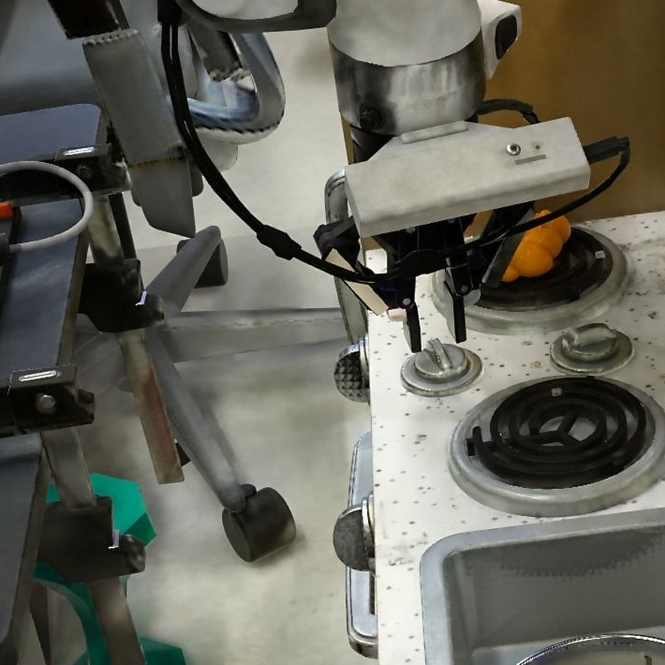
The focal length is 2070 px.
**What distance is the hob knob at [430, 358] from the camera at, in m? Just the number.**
1.32

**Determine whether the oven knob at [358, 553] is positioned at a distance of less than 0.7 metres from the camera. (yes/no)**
no

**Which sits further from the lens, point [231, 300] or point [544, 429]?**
point [231, 300]

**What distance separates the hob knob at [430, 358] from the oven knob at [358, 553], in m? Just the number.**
0.14

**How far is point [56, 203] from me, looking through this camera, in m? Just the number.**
1.30

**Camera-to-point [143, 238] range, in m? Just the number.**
2.81

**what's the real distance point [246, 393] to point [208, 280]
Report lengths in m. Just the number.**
0.25

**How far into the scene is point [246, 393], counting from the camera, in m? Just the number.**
2.42

